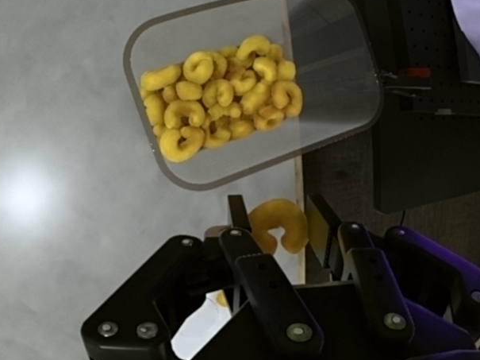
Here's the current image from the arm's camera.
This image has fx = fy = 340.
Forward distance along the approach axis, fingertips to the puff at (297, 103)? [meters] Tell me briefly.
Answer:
Around 0.153 meters forward.
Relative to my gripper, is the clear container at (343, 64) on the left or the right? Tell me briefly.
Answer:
Right.
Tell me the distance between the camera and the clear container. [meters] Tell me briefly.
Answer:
0.231 meters or so.
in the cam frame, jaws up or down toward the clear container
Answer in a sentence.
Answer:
Shift up, then it points at the clear container.
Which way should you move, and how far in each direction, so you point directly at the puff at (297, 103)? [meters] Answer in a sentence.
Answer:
The move is 0.048 meters right and 0.036 meters up.
